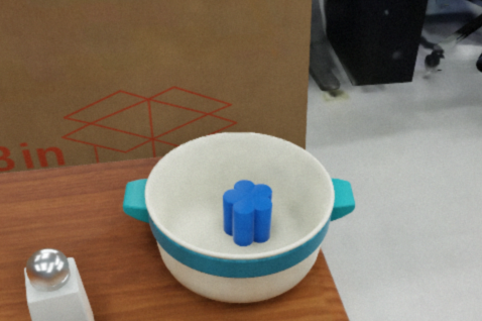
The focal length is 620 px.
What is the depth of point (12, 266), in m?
0.453
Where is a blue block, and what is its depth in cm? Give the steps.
Position in the image: (248, 209)
Endpoints: (247, 179), (247, 246)
Size in the image = 246 - 179 = 67 px
Actual size ≈ 5.1 cm
Depth = focal length × actual size / size in the image = 620 × 5.1 / 67 = 47.2 cm
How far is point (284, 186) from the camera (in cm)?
49.8
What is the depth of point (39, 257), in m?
0.353
